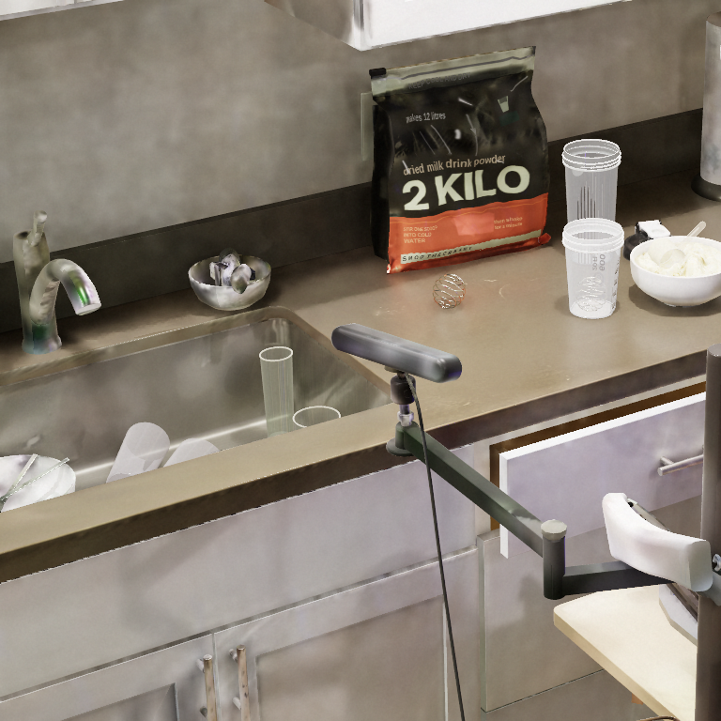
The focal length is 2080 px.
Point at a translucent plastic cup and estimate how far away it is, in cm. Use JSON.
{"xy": [589, 282], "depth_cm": 311.0}
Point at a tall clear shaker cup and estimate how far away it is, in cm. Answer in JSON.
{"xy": [584, 188], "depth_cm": 326.6}
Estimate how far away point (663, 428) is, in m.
2.974
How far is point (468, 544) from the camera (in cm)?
294.6
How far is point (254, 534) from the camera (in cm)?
274.4
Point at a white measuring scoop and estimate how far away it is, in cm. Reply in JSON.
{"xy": [666, 249], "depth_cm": 318.3}
